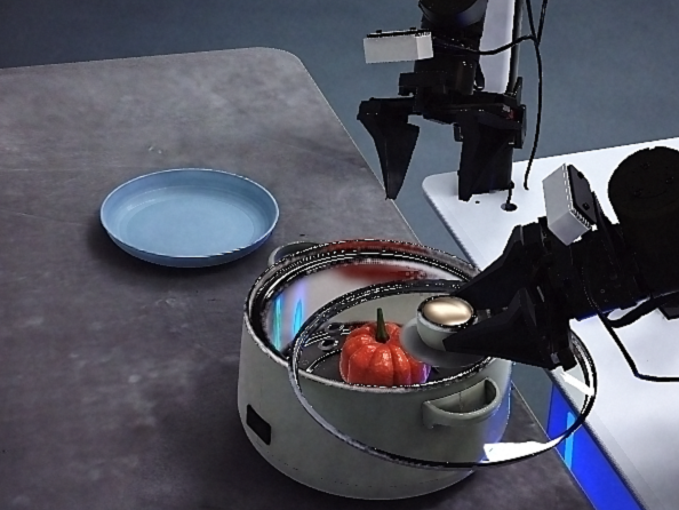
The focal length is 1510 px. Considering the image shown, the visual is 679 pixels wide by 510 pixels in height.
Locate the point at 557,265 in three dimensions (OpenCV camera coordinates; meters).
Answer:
(0.157, 0.008, 1.086)

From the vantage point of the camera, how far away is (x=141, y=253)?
5.304 ft

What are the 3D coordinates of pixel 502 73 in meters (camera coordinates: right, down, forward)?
(0.183, -0.203, 1.691)

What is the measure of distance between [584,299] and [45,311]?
2.202ft

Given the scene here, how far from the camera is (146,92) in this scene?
6.574 feet

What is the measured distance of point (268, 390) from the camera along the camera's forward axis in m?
1.293

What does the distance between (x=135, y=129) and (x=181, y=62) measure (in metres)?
0.211

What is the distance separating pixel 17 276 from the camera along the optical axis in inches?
63.51

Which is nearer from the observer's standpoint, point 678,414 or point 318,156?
point 678,414

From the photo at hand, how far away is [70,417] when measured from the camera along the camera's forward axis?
141.1cm

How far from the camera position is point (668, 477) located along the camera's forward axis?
1364 mm

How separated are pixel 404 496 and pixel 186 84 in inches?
34.92

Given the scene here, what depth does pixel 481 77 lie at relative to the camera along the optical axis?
4.704 ft

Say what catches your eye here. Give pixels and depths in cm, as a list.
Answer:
- blue plate (223, 226): 170.6 cm

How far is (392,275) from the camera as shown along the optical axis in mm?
1438

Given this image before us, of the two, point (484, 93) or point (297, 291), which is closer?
point (297, 291)

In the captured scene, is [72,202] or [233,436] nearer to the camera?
[233,436]

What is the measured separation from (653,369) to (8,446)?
2.055ft
